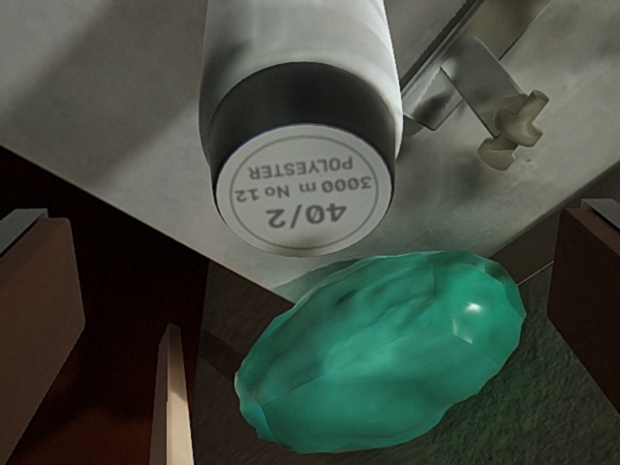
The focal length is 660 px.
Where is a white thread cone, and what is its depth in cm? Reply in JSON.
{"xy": [303, 78], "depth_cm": 10.8}
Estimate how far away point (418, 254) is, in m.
0.278
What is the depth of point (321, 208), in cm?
11.4
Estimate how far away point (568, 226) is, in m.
0.078
